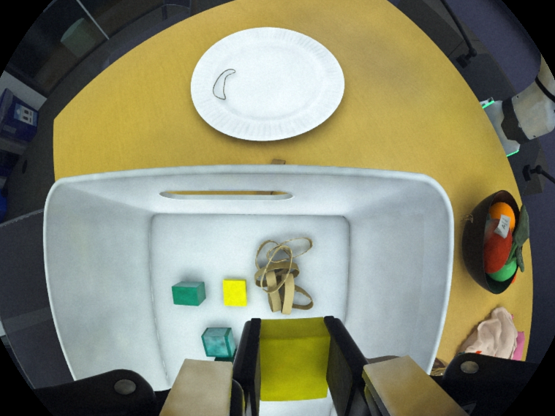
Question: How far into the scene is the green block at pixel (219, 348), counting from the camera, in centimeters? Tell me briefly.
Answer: Estimated at 20.9 cm.

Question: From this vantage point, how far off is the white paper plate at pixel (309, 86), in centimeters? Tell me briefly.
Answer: 27.2 cm or so.

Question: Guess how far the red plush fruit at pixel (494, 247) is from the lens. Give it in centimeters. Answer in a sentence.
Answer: That's 17.1 cm.

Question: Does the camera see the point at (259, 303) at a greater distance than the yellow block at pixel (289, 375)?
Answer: Yep.

